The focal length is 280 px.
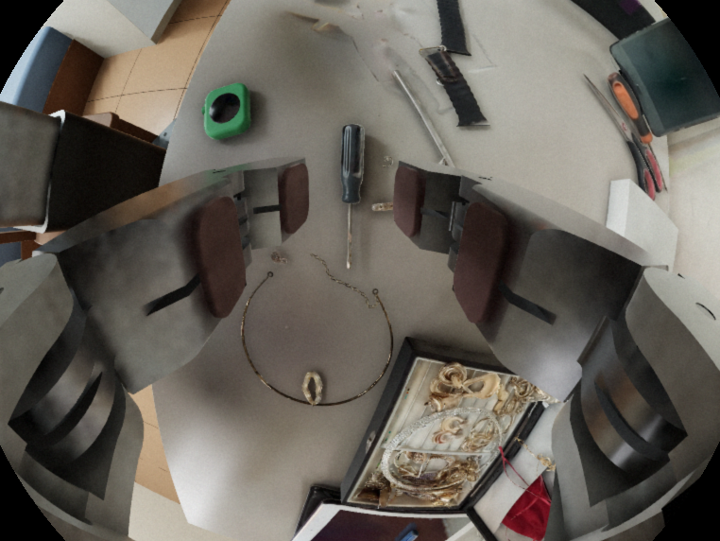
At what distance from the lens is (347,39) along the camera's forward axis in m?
0.183

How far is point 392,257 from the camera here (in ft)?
0.702

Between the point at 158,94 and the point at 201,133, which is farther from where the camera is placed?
the point at 158,94

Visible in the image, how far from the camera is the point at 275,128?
0.193 meters

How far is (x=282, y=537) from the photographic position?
0.271 meters

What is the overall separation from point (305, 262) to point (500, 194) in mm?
168

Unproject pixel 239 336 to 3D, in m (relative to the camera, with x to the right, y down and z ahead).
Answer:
(-0.104, 0.057, 0.217)

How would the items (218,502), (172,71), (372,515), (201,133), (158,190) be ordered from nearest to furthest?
(158,190)
(201,133)
(372,515)
(218,502)
(172,71)

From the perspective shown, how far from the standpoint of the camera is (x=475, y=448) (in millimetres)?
226

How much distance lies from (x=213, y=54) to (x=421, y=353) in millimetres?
324

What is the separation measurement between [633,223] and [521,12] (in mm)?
273

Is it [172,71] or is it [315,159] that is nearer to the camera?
[315,159]

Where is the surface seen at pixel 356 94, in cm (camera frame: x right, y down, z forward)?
(-0.3, -14.3, 19.2)

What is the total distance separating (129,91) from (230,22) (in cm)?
129.6

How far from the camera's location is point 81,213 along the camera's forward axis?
0.686 ft

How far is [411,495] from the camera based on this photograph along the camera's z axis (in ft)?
0.789

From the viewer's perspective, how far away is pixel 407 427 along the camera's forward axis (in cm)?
21.4
